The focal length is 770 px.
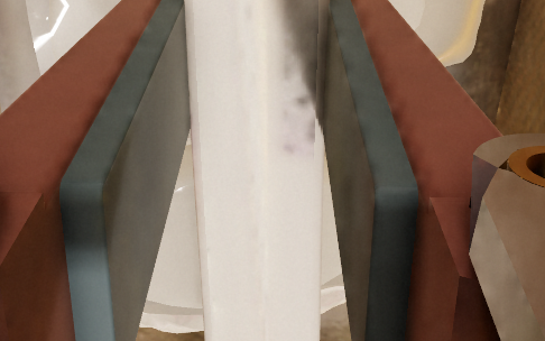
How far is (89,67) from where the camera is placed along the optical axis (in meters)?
0.074

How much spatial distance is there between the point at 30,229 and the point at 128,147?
0.056 ft

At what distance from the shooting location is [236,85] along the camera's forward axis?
4.18 inches

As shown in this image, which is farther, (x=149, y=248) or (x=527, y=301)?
(x=149, y=248)

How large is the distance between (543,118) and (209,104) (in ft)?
0.255

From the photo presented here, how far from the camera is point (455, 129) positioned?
0.200 ft

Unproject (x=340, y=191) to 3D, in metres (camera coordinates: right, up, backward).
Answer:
(0.007, -0.002, -0.081)

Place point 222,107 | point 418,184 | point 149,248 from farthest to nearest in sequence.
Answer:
point 222,107
point 149,248
point 418,184

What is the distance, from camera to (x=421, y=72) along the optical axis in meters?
0.073

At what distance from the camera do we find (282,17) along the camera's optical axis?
0.331ft

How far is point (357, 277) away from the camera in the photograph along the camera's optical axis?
65mm

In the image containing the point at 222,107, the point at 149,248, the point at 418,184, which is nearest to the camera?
the point at 418,184

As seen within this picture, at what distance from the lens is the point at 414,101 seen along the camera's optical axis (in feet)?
0.218

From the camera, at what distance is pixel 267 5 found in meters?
0.100

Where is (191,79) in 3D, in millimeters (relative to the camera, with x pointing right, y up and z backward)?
(-11, 13, -107)

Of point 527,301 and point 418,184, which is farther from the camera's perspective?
point 418,184

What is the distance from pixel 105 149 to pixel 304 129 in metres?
0.053

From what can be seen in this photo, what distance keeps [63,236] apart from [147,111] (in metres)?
0.021

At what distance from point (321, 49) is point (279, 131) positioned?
14 millimetres

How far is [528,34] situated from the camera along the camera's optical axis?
0.505ft

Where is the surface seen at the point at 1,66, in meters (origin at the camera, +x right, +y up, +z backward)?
(-0.048, 0.018, -0.137)

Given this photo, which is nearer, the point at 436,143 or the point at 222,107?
the point at 436,143
